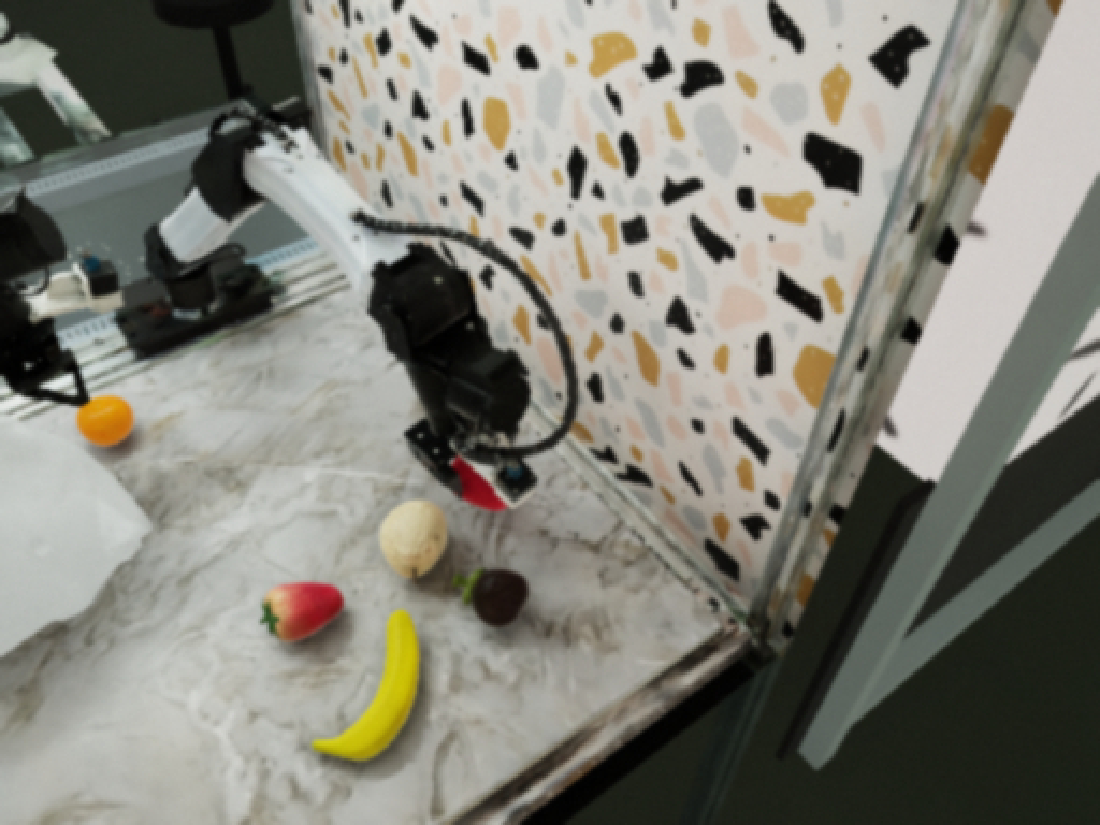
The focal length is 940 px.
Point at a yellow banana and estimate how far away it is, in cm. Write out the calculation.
Location: (398, 643)
Edges: (343, 758), (416, 638)
Span in the image = √((416 - 343)² + (758 - 638)²) = 140 px
Physical span ≈ 12.9 cm
Distance = focal length · physical span / span in the image = 940 · 12.9 / 140 = 86.6 cm
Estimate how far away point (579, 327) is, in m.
1.10
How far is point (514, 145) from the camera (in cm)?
106.0
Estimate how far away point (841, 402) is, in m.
0.75
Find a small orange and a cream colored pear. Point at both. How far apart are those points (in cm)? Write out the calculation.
Small orange: pixel (97, 420), depth ≈ 107.7 cm
Cream colored pear: pixel (409, 555), depth ≈ 96.2 cm
Offset across the image ≈ 39.9 cm
Depth offset = 107.7 - 96.2 = 11.5 cm
Total distance = √(offset across the image² + depth offset²) = √(39.9² + 11.5²) = 41.5 cm
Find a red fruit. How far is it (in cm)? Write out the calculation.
Location: (293, 604)
Edges: (264, 612), (341, 612)
Span in the image = 341 - 264 = 77 px
Physical span ≈ 7.4 cm
Distance = focal length · physical span / span in the image = 940 · 7.4 / 77 = 90.3 cm
